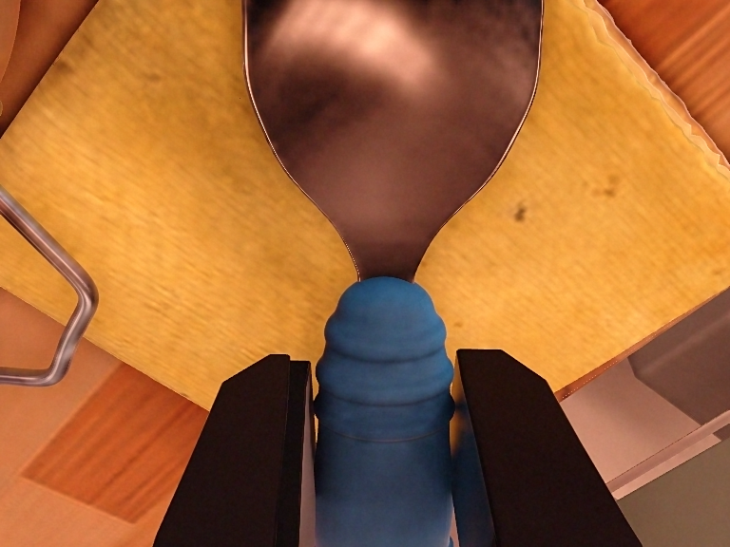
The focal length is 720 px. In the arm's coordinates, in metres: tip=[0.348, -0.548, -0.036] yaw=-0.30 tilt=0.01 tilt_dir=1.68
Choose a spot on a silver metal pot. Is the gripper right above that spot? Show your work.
Silver metal pot: at (12, 215)
Spot straight below the gripper: (381, 299)
Gap right in the image ≈ -0.048 m
Gap up in the image ≈ 0.030 m
Image right, in the arm's axes = (cos(yaw), sin(yaw)) = (cos(-0.30), sin(-0.30)) = (0.955, -0.296)
Image up, in the arm's axes = (-sin(yaw), cos(yaw)) = (0.296, 0.955)
Move = gap right × image right + gap up × image up = -0.048 × (0.955, -0.296) + 0.030 × (0.296, 0.955) = (-0.037, 0.043) m
Goal = tip + move = (0.348, -0.548) + (-0.037, 0.043) = (0.311, -0.505) m
Length of the move = √((-0.037)² + 0.043²) = 0.057 m
Lined up (within 0.02 m)? 0.057 ≥ 0.02, so no
